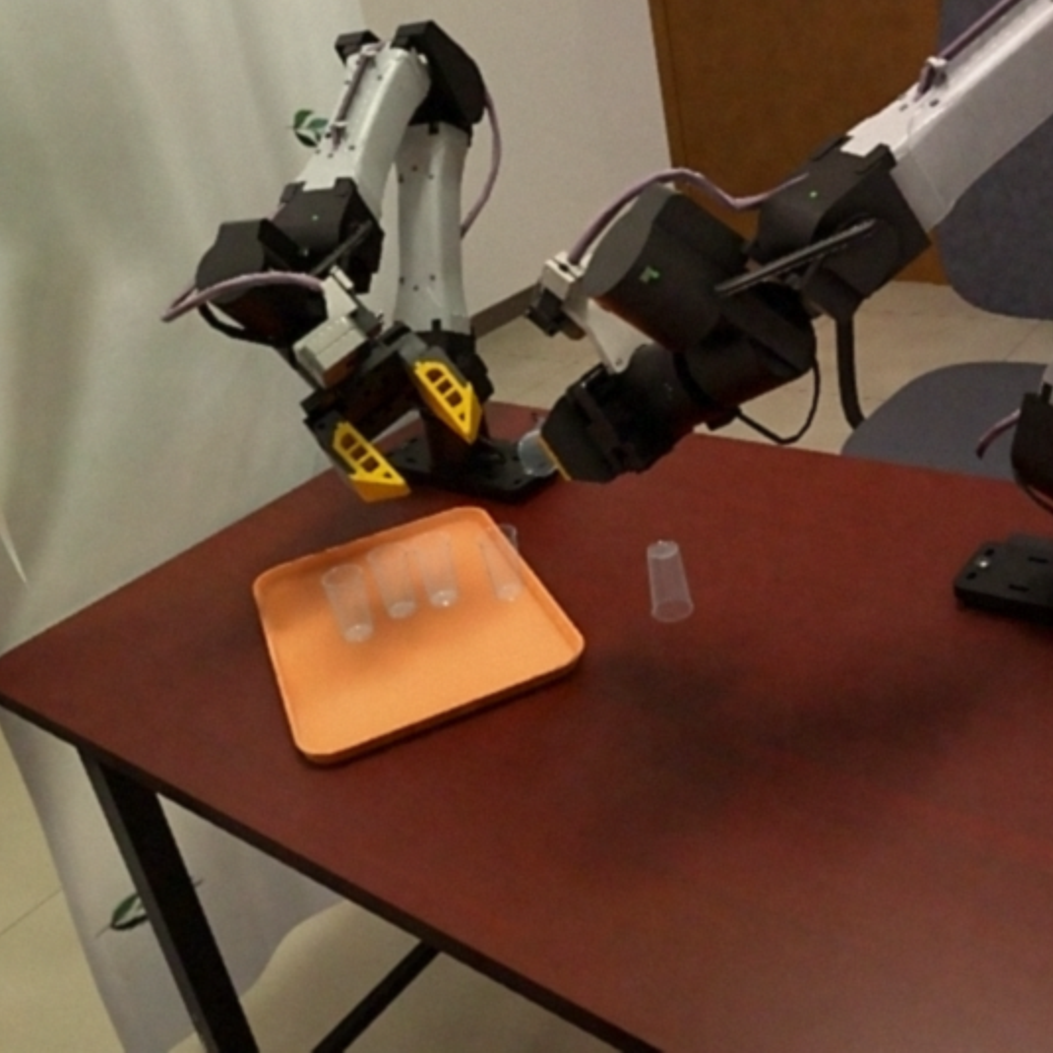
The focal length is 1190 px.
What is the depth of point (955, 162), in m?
0.633
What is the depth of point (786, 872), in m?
0.653
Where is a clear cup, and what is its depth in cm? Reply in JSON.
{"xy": [349, 615], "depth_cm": 92.3}
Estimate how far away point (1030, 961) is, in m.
0.577
